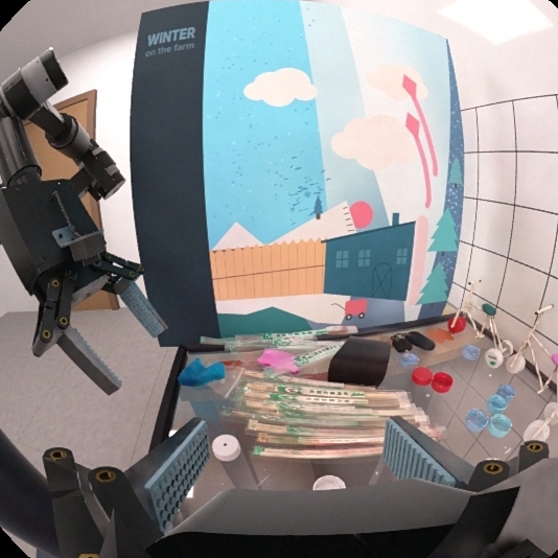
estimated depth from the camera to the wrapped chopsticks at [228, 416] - 286 mm
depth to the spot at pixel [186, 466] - 78 mm
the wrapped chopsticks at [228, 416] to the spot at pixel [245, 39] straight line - 534 mm
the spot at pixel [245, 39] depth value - 281 mm
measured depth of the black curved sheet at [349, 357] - 329 mm
